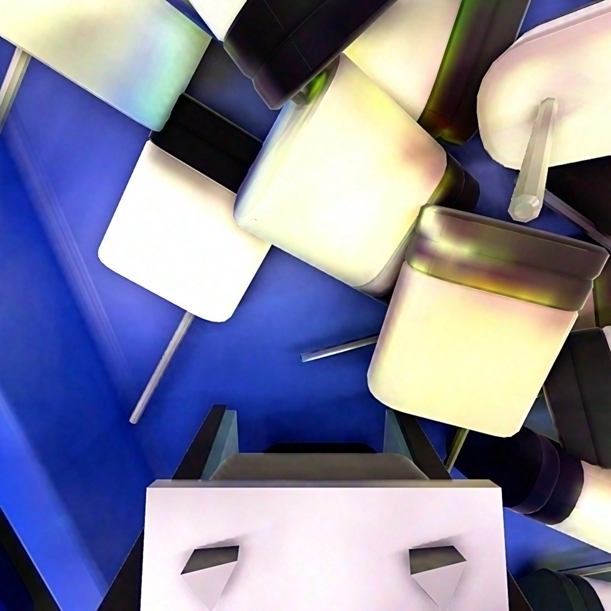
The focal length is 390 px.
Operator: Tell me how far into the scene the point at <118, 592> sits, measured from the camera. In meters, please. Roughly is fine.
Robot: 0.06
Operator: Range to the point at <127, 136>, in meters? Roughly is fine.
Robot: 0.11
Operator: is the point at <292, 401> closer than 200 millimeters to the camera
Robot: yes
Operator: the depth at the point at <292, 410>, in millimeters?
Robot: 131
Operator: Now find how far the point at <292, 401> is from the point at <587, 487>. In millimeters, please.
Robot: 82
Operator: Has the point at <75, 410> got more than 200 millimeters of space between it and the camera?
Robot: no
